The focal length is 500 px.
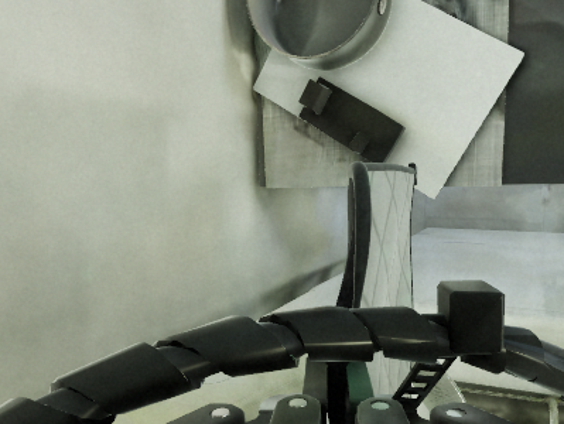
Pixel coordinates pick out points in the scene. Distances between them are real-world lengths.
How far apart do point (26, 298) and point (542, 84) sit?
0.575 m

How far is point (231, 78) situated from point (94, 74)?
0.236m

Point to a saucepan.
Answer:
[308, 0]

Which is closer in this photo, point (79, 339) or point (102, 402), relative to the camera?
point (102, 402)

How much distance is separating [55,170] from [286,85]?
356 mm

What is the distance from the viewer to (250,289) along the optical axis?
741 mm

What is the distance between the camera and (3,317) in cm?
39.8

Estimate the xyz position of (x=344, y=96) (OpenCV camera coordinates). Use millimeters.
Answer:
(82, -148, 649)

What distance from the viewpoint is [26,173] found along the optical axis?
414 mm

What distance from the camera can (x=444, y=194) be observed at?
1334 millimetres

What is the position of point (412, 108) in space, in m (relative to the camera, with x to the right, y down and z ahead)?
(0.167, -0.132, 0.630)

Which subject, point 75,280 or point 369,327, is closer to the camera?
point 369,327

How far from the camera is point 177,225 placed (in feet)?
1.915

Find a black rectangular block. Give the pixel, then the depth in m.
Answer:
(363, 136), 0.636 m

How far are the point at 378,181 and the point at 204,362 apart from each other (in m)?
0.169

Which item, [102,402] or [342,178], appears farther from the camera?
[342,178]

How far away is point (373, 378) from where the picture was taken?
0.218m

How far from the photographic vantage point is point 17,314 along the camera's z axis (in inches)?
16.07

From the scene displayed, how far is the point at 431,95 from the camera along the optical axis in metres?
0.618
